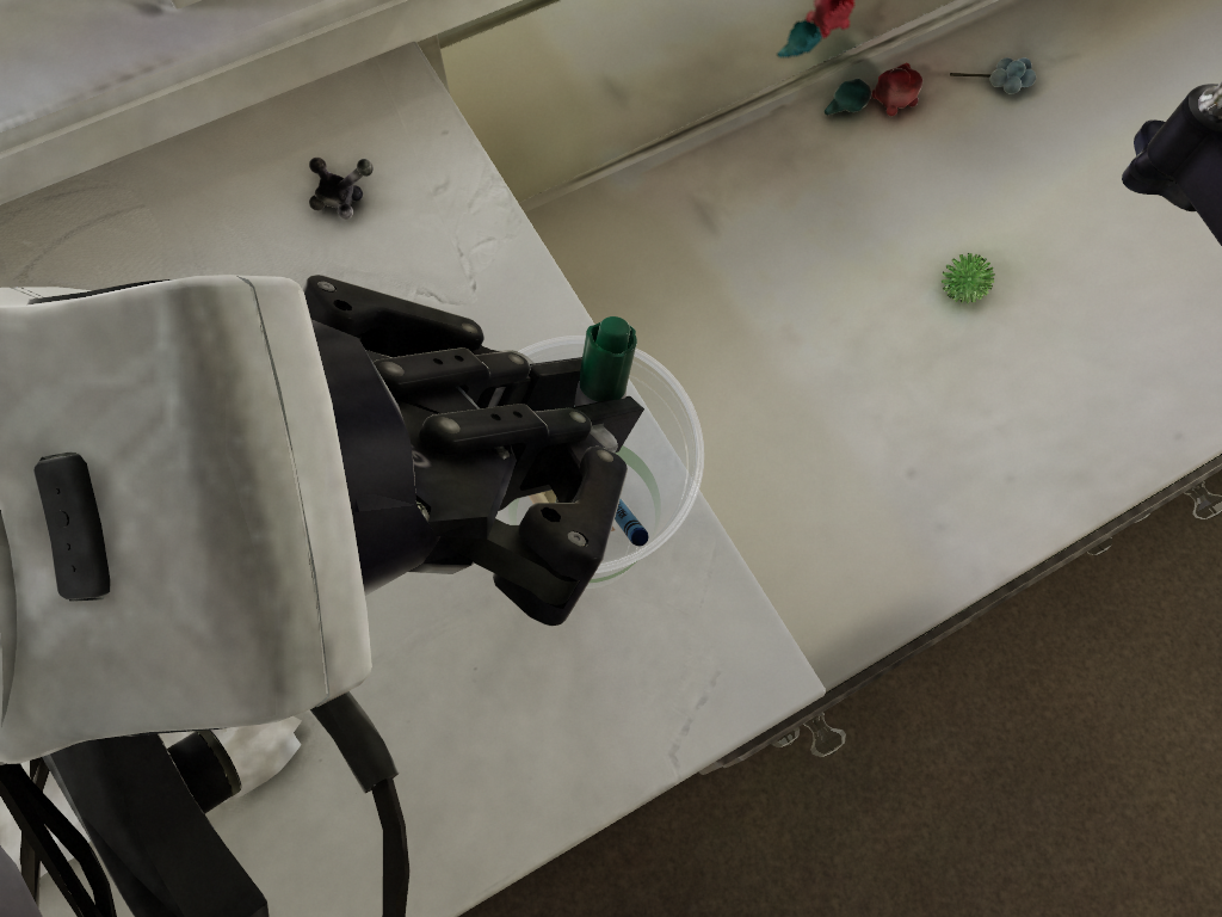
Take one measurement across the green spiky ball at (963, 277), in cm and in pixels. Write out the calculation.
True size ~ 4.0 cm
Edges: (941, 274), (993, 282)
Size in pixels = sqrt((993 - 941)**2 + (282 - 274)**2) = 53 px
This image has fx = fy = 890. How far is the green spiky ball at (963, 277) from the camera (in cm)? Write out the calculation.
Distance = focal length * true size / size in pixels = 890 * 4.0 / 53 = 67.2 cm
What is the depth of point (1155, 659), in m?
1.479
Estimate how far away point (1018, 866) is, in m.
1.362
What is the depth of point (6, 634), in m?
0.134
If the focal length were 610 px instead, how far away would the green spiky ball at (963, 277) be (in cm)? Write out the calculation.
Distance = focal length * true size / size in pixels = 610 * 4.0 / 53 = 46.0 cm
